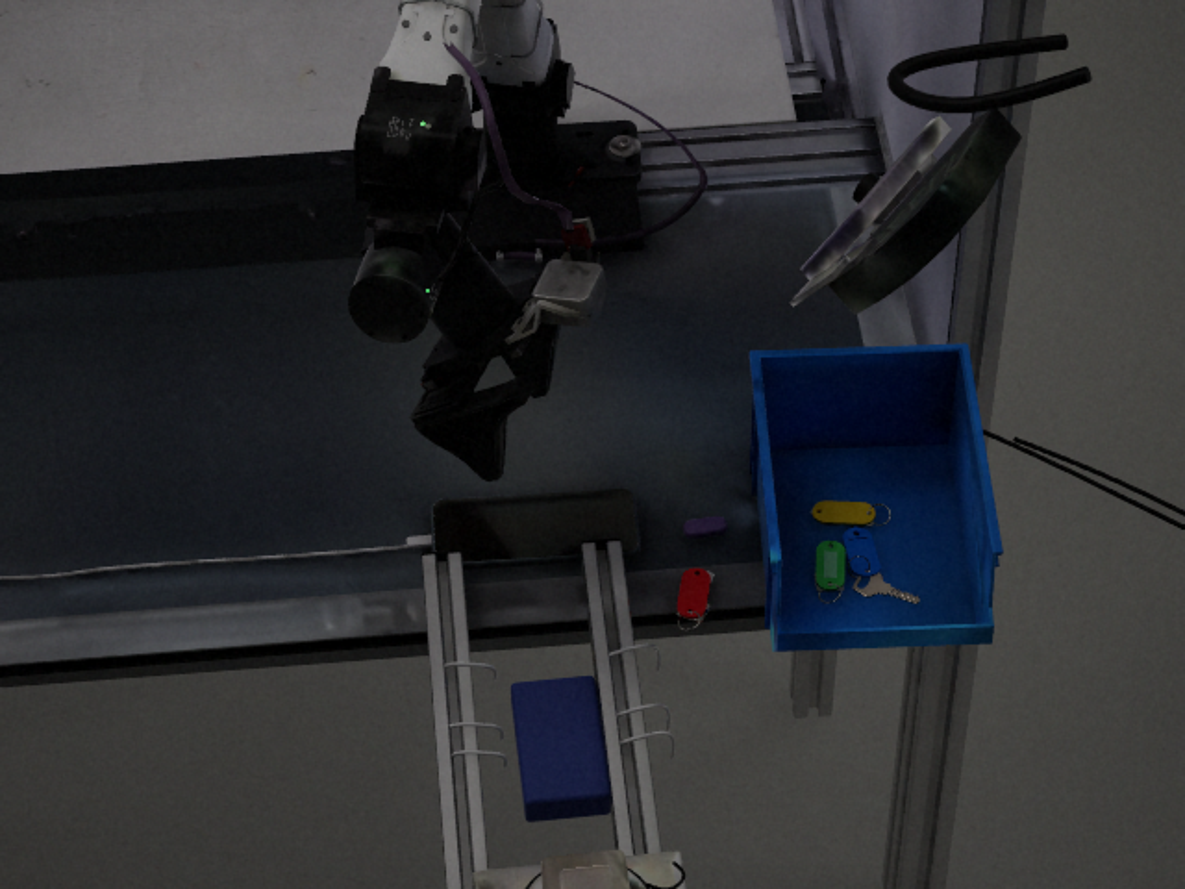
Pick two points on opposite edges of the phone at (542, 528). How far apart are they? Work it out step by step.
Real span ≈ 15.8 cm
Opposite edges: (431, 536), (638, 523)
Span in the image = √((638 − 431)² + (536 − 523)²) = 207 px
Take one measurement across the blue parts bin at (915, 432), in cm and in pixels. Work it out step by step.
Real span ≈ 18.3 cm
Opposite edges: (757, 501), (994, 492)
Span in the image = √((994 − 757)² + (501 − 492)²) = 237 px
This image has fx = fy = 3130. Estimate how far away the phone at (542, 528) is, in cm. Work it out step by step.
Distance from the camera = focal length × real span / span in the image = 3130 × 15.8 / 207 = 238.9 cm
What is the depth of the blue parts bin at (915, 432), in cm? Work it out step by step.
Distance from the camera = focal length × real span / span in the image = 3130 × 18.3 / 237 = 241.7 cm
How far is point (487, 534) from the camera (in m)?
2.380
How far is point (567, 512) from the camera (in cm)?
239.4
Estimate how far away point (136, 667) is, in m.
2.344
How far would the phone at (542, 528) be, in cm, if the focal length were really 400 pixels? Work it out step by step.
Distance from the camera = focal length × real span / span in the image = 400 × 15.8 / 207 = 30.5 cm
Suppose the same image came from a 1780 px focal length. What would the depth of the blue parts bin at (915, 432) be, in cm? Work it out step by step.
Distance from the camera = focal length × real span / span in the image = 1780 × 18.3 / 237 = 137.4 cm
